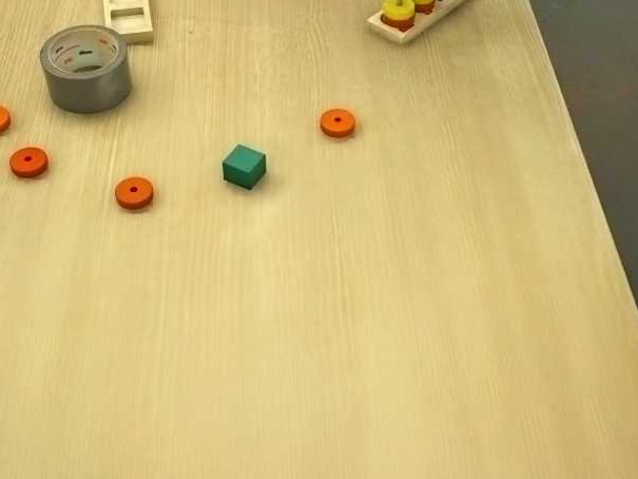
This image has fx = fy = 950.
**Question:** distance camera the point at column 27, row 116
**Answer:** 102.1 centimetres

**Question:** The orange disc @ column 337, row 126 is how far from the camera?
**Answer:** 100.1 centimetres

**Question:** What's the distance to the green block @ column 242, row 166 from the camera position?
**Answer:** 93.8 centimetres

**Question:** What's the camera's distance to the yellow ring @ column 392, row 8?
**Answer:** 110.5 centimetres

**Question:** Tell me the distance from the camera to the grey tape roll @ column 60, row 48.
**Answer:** 104.2 centimetres

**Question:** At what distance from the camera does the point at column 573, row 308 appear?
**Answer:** 85.7 centimetres

